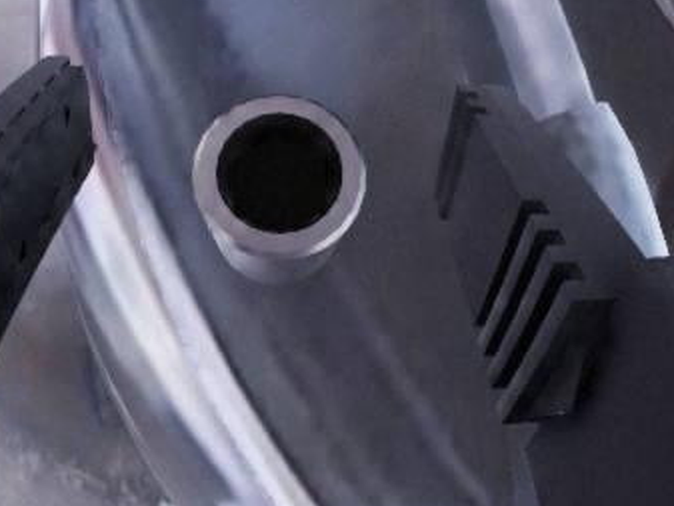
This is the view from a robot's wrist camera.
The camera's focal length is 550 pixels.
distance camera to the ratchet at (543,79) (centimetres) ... 10.7
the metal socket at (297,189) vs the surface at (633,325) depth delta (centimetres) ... 5.3
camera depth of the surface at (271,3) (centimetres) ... 12.3
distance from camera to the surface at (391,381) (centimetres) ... 12.1
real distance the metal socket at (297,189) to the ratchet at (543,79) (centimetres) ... 6.0
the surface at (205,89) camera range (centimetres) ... 12.1
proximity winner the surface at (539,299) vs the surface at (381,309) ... surface at (539,299)
